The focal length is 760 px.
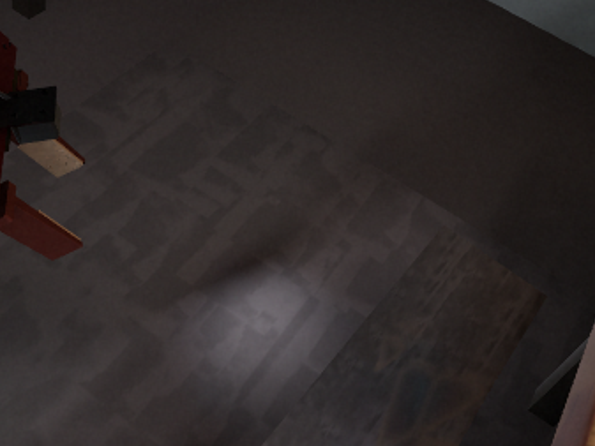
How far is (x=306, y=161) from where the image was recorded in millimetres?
1913

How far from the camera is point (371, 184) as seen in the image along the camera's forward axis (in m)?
1.918

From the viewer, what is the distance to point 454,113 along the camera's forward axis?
2.162 meters

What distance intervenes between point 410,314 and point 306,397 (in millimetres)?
216

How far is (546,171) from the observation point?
2100mm

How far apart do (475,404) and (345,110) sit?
1.134 meters

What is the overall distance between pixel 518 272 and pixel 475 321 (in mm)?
735

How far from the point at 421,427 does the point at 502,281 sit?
0.997 ft

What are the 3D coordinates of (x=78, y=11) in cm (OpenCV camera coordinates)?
(-60.5, -58.8, 205.6)

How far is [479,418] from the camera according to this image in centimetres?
159.3

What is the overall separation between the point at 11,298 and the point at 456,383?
0.885m

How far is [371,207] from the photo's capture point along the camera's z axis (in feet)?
6.138

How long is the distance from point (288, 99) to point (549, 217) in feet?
2.480

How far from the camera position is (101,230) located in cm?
165.1

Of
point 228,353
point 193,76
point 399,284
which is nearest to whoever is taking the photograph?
point 399,284

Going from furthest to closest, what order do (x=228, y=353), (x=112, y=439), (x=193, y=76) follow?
(x=193, y=76), (x=228, y=353), (x=112, y=439)

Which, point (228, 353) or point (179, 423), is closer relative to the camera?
point (179, 423)

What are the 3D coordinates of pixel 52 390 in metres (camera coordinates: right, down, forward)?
(-0.444, 0.299, 1.423)

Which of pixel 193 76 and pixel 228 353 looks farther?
pixel 193 76

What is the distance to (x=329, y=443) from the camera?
3.284 ft

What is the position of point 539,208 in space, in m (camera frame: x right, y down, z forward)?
(0.637, -0.041, 2.004)

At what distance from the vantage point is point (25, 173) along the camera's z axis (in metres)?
1.692
